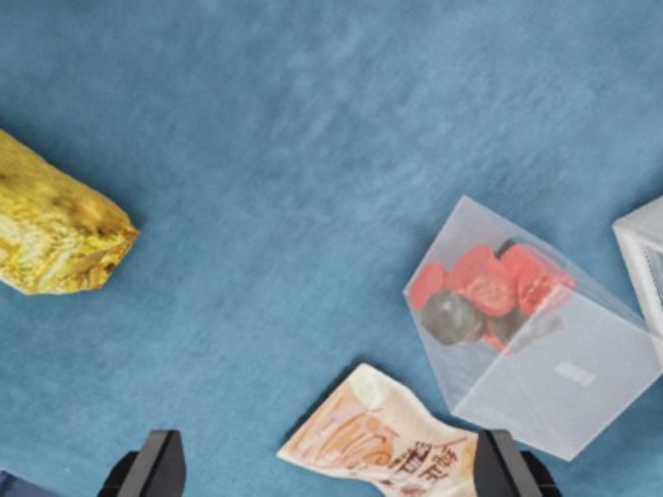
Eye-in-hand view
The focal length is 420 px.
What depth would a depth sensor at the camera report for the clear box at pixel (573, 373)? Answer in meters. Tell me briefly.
0.196m, roughly.
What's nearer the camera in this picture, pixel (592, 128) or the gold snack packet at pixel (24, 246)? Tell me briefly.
It looks like the gold snack packet at pixel (24, 246) is nearer.
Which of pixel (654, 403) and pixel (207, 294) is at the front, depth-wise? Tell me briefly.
Pixel (207, 294), it seems.
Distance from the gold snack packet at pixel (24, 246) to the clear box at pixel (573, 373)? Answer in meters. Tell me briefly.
Somewhere around 0.278m.
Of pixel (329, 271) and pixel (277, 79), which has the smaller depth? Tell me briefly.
Pixel (277, 79) is the nearer one.
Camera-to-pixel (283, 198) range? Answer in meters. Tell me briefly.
Looks like 0.268m.
